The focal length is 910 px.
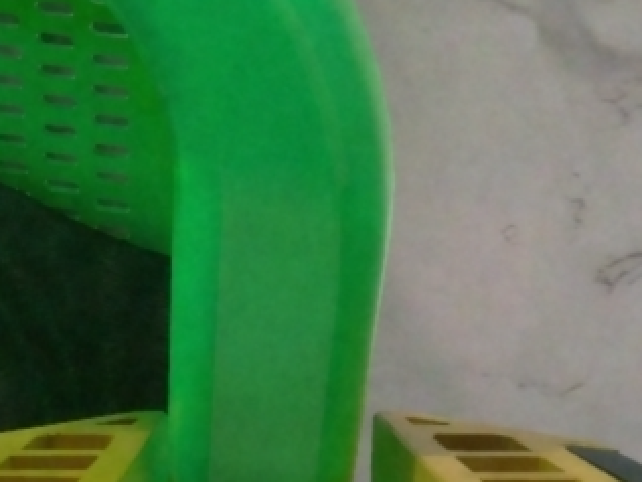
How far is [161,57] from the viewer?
8.8 centimetres

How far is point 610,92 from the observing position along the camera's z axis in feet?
0.641

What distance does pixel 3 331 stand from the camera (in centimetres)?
15.8

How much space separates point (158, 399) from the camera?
7.66 inches

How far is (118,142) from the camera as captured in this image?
0.204 m

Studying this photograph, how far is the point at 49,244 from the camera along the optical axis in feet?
0.627

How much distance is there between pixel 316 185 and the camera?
0.094 metres

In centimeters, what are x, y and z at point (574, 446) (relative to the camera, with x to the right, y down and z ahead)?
(3.2, 2.5, 12.4)

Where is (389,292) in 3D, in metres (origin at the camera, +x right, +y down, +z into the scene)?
(0.016, 0.012, 0.228)

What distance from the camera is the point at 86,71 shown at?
0.637 feet

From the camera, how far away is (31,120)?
0.202 metres
